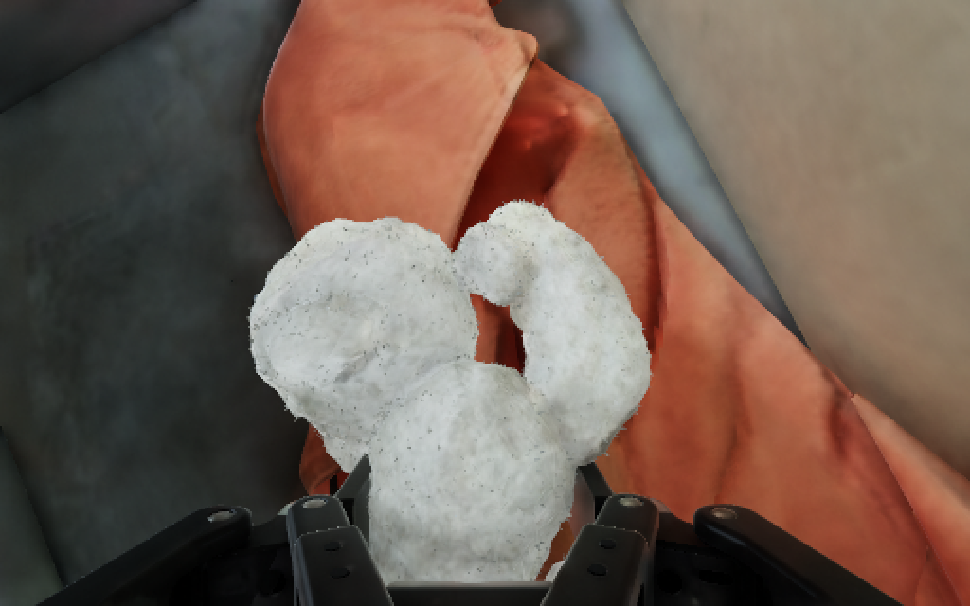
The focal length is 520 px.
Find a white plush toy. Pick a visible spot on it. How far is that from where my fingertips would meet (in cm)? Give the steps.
Where the fingertips would meet: at (477, 480), depth ≈ 16.7 cm
White plush toy: at (419, 391), depth ≈ 12.7 cm
Ahead = object depth - fingertip depth = 12.7 - 16.7 = -4.0 cm
Right of the fingertips ≈ -1.3 cm
Down from the fingertips ≈ -3.5 cm
Straight-line distance = sqrt(ahead^2 + right^2 + down^2) = sqrt((-4.0)^2 + (-1.3)^2 + (-3.5)^2) = 5.5 cm
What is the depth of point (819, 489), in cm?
19.8
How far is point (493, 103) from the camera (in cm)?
19.4
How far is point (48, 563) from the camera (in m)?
0.28
